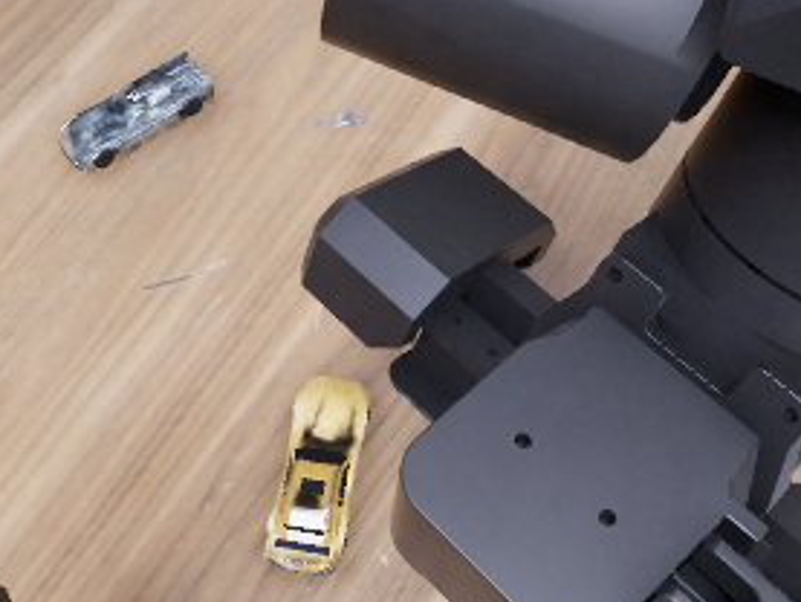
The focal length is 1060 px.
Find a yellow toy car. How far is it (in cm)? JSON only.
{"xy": [322, 528], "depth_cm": 38.4}
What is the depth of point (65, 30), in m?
0.53
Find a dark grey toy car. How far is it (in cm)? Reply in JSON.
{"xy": [114, 114], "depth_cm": 48.6}
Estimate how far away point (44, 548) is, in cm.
40.5
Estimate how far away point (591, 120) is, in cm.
17.8
